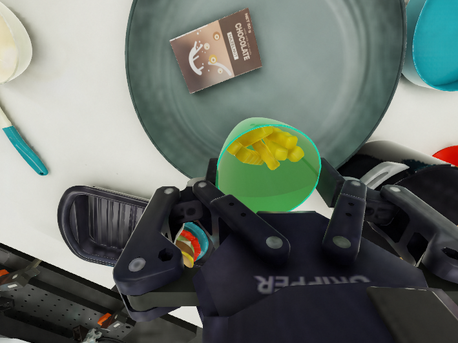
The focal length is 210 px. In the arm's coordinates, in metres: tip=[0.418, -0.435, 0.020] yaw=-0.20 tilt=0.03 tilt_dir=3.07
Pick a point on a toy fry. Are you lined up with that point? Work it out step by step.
Toy fry: pixel (243, 155)
Where the gripper would land: (259, 148)
Offset right in the image ≈ -0.016 m
Offset up in the image ≈ 0.005 m (measured parallel to the ground, though from here the point appears below the landing spot)
Image right, in the arm's axes = (cos(yaw), sin(yaw)) = (cos(-0.20), sin(-0.20)) = (0.980, -0.199)
Image up, in the arm's axes = (-sin(yaw), cos(yaw)) = (0.199, 0.980)
Move = offset right × image right + offset up × image up = -0.016 × (0.980, -0.199) + 0.005 × (0.199, 0.980) = (-0.015, 0.008) m
Target = tip + move = (0.418, -0.435) + (-0.015, 0.008) = (0.403, -0.427) m
Length of the move = √((-0.015)² + 0.008²) = 0.017 m
Lined up (within 0.02 m)? 0.017 < 0.02, so yes
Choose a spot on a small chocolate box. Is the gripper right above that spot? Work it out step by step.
Small chocolate box: pixel (237, 54)
Where the gripper would land: (259, 148)
Offset right in the image ≈ -0.024 m
Offset up in the image ≈ 0.081 m
Image right, in the arm's axes = (cos(yaw), sin(yaw)) = (cos(-0.20), sin(-0.20)) = (0.980, -0.199)
Image up, in the arm's axes = (-sin(yaw), cos(yaw)) = (0.199, 0.980)
Move = offset right × image right + offset up × image up = -0.024 × (0.980, -0.199) + 0.081 × (0.199, 0.980) = (-0.007, 0.084) m
Target = tip + move = (0.418, -0.435) + (-0.007, 0.084) = (0.411, -0.351) m
Length of the move = √((-0.007)² + 0.084²) = 0.084 m
Lined up (within 0.02 m)? 0.084 ≥ 0.02, so no
